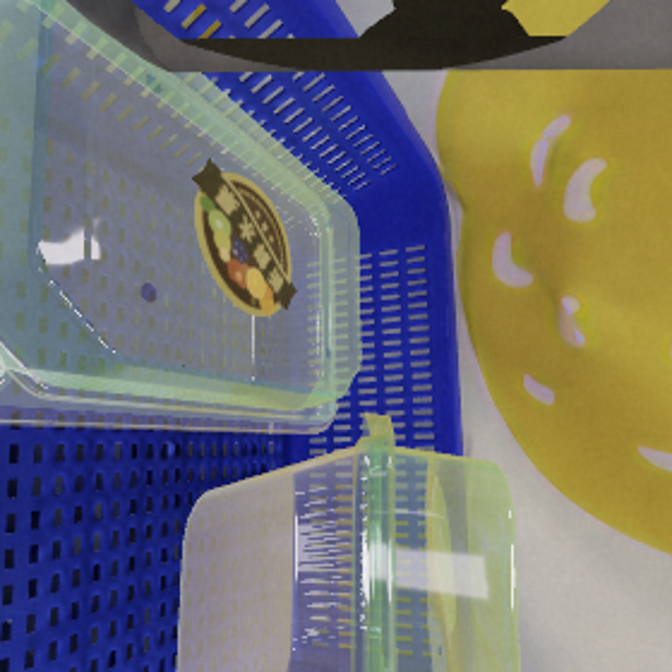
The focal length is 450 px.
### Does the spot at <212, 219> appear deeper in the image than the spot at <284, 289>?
No.

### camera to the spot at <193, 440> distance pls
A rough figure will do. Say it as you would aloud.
Twenty-two centimetres.

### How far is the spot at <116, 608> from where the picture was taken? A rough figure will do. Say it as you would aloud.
Eighteen centimetres.

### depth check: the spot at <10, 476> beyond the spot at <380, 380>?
No.

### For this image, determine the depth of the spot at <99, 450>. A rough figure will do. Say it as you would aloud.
Twenty centimetres.

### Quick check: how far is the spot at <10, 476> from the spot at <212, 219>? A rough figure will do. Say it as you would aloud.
Eleven centimetres.

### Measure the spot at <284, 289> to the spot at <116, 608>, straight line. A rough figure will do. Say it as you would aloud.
Fifteen centimetres.

